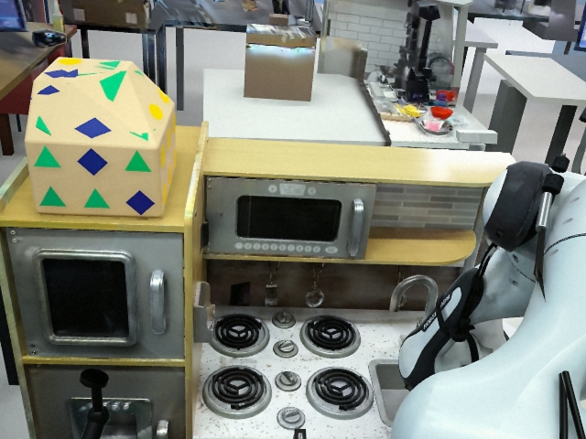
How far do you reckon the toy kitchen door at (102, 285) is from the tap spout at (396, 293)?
0.60m.
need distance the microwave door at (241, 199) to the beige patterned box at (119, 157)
0.33m.
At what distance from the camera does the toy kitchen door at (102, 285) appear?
0.92m.
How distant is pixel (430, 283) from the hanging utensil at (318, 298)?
0.25m.
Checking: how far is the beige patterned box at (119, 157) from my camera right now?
0.83m.
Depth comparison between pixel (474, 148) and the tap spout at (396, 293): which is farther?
Pixel (474, 148).
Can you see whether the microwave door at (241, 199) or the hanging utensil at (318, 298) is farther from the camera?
The hanging utensil.
